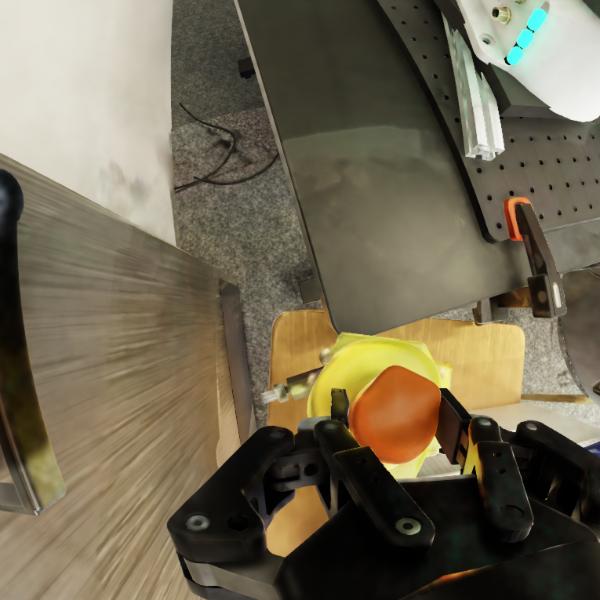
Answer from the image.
1. Not the pixel distance, the real one: how far is the surface at column 369, row 484 from the clamp at column 542, row 288, in metres? Number only.
0.240
2. What is the range offset of the surface at column 159, row 314 behind the clamp at column 542, row 288, in metres? Number only.
0.208
3. How far is the surface at column 369, row 484 from where the picture was taken, in metres? Number only.
0.077
4. Which sits closer to the camera, the surface at column 422, row 572 or the surface at column 368, row 238, in this frame?
surface at column 422, row 572
5. Find the depth of the surface at column 530, row 238. [metres] Number only.
0.242
6. closest to cam between the surface at column 129, row 534 and the surface at column 29, row 402?
surface at column 29, row 402
7. how far between the surface at column 29, row 402 and the surface at column 530, row 238
[metres] Number only.
0.336
